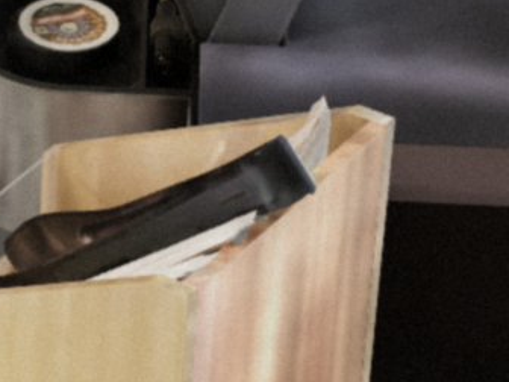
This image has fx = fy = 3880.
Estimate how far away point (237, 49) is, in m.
1.876
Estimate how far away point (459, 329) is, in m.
1.872
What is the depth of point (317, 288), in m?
1.680
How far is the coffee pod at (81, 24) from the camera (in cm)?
196.0
